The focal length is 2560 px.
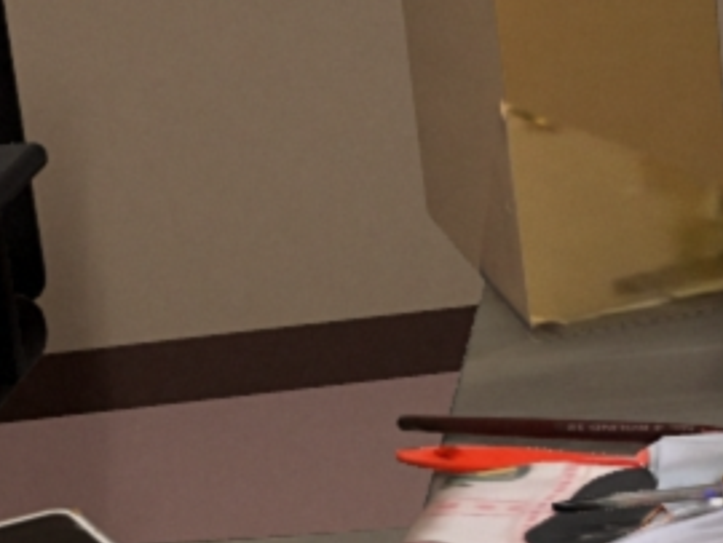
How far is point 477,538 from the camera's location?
95.3 centimetres

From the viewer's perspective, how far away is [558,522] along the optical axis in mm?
957

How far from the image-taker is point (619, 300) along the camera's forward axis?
1.193 m

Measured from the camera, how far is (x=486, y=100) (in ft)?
3.965

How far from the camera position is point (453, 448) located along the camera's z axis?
1043 millimetres

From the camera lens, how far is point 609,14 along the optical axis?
3.802 feet

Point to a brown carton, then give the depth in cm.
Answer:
[544, 124], 116.7 cm

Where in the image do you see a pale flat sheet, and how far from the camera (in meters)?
[676,538], 0.916 meters
